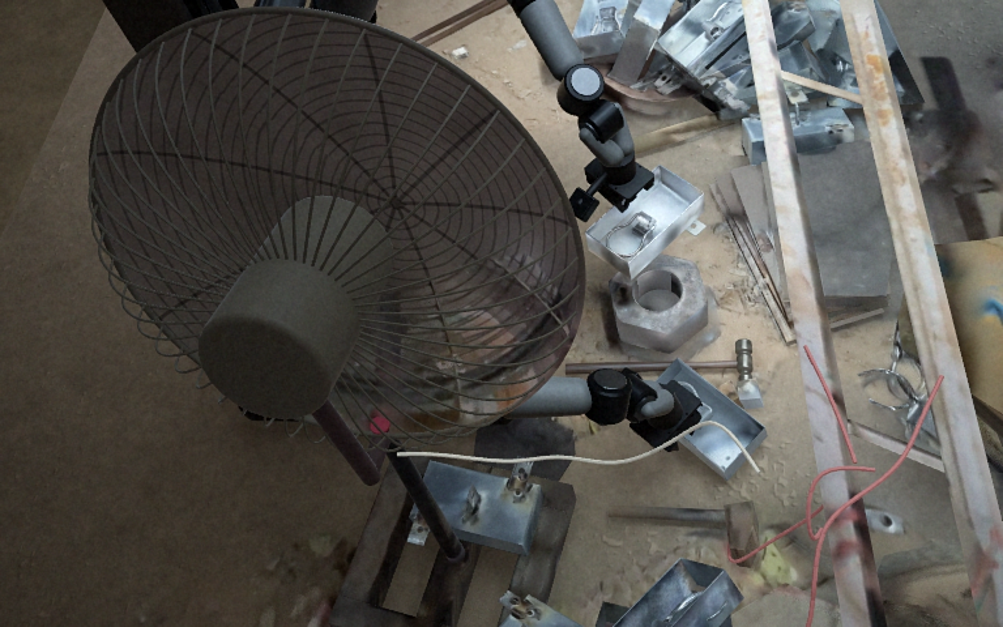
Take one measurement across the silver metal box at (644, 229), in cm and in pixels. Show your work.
Real size ≈ 19.8 cm
Edge pixels: (607, 263), (693, 186)
Apparent size = √((693 − 607)² + (263 − 186)²) = 115 px
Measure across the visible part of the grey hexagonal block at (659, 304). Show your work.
Real size ≈ 15.7 cm
Edge pixels: (615, 316), (704, 293)
Apparent size = √((704 − 615)² + (316 − 293)²) = 92 px
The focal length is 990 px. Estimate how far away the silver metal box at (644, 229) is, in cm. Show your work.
Distance from the camera = focal length × real size / apparent size = 990 × 19.8 / 115 = 170.5 cm
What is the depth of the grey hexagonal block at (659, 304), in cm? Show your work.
Distance from the camera = focal length × real size / apparent size = 990 × 15.7 / 92 = 168.9 cm
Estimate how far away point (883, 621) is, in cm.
104.8
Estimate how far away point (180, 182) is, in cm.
100.2
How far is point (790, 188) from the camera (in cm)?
137.9
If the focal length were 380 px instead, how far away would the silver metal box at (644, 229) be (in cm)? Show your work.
Distance from the camera = focal length × real size / apparent size = 380 × 19.8 / 115 = 65.4 cm
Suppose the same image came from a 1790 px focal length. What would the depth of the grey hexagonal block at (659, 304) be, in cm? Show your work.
Distance from the camera = focal length × real size / apparent size = 1790 × 15.7 / 92 = 305.5 cm
